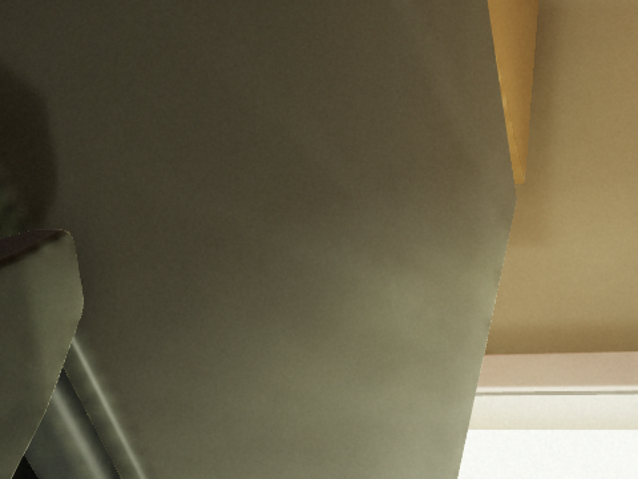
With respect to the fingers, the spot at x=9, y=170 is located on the left.
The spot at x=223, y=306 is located 65 mm from the end effector's fingertips.
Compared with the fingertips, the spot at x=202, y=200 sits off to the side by 39 mm to the left.
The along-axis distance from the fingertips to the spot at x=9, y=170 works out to 8 mm.
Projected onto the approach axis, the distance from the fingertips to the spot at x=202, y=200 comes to 49 mm.
